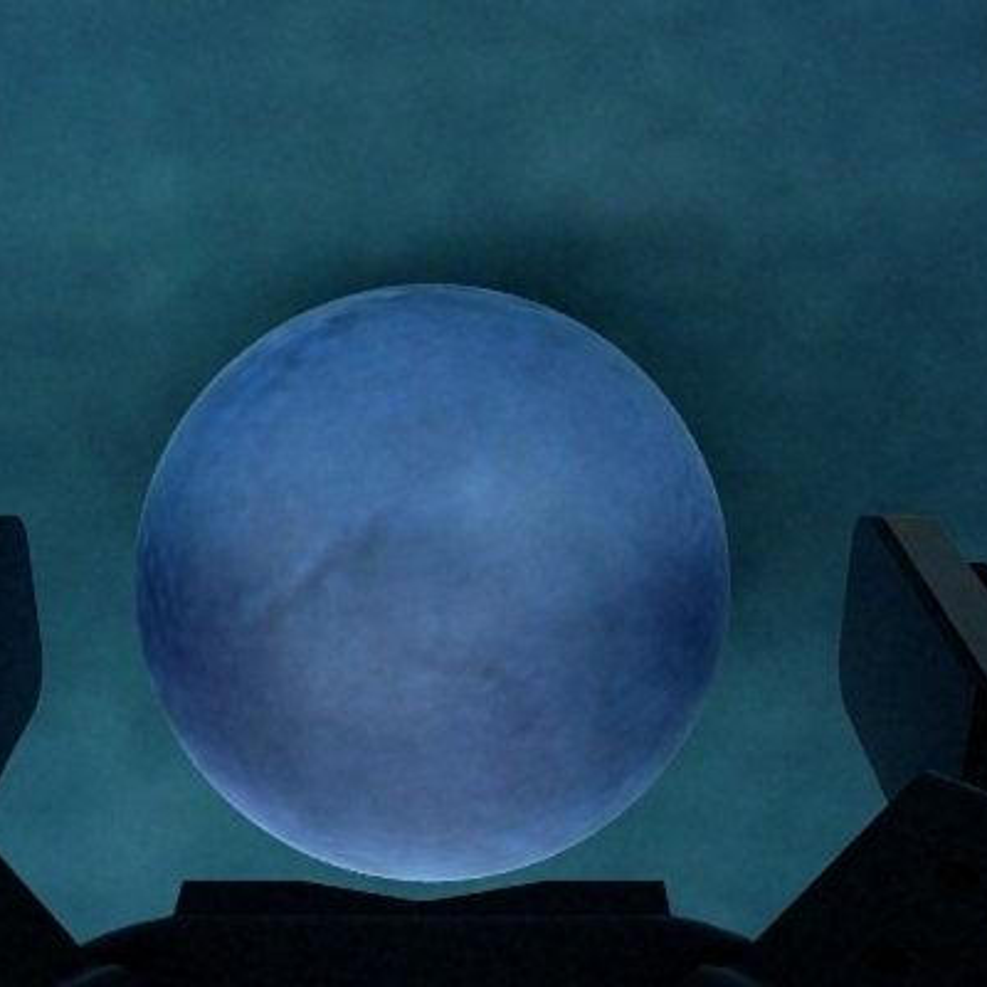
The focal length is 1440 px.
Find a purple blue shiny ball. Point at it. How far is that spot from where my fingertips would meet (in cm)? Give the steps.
Where the fingertips would meet: pixel (440, 572), depth: about 15.7 cm
Purple blue shiny ball: pixel (341, 635), depth: about 12.5 cm
Ahead = object depth - fingertip depth = 12.5 - 15.7 = -3.2 cm
Right of the fingertips: about -0.8 cm
Down from the fingertips: about 0.4 cm
Straight-line distance = sqrt(ahead^2 + right^2 + down^2) = sqrt((-3.2)^2 + (-0.8)^2 + 0.4^2) = 3.3 cm
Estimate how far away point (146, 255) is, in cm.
17.2
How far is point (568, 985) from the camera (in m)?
0.08
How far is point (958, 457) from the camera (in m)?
0.18
